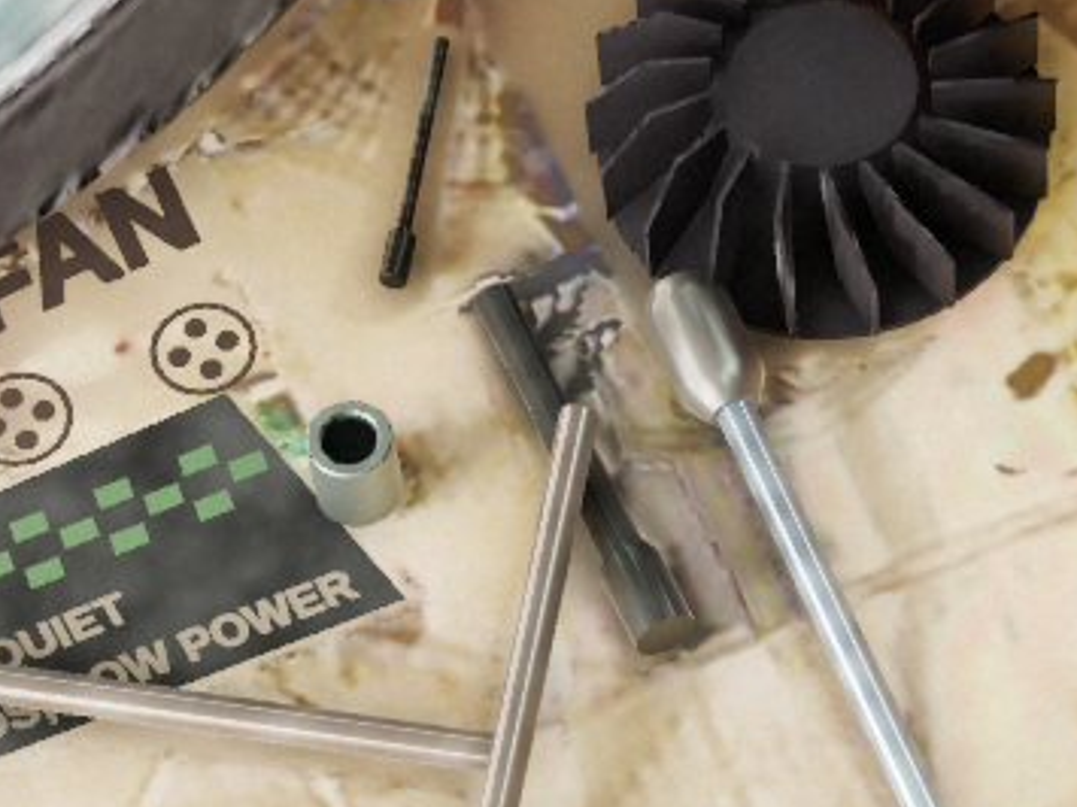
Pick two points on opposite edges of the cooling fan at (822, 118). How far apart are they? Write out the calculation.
Real span ~ 12.8 cm
Edge pixels: (586, 118), (1058, 118)
Apparent span = 1058 - 586 = 472 px
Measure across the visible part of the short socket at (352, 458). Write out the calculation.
Real span ~ 3.6 cm
Edge pixels: (341, 401), (367, 527)
Apparent span = sqrt((367 - 341)**2 + (527 - 401)**2) = 129 px
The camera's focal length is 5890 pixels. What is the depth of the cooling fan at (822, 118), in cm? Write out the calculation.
Distance from the camera = focal length * real span / apparent span = 5890 * 12.8 / 472 = 159.7 cm
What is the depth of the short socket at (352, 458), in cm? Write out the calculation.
Distance from the camera = focal length * real span / apparent span = 5890 * 3.6 / 129 = 164.4 cm
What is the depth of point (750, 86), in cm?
158.0
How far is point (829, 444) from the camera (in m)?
1.565
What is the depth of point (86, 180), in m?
1.565
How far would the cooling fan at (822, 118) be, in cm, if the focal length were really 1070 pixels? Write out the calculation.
Distance from the camera = focal length * real span / apparent span = 1070 * 12.8 / 472 = 29.0 cm
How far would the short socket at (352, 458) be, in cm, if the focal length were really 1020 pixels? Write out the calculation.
Distance from the camera = focal length * real span / apparent span = 1020 * 3.6 / 129 = 28.5 cm
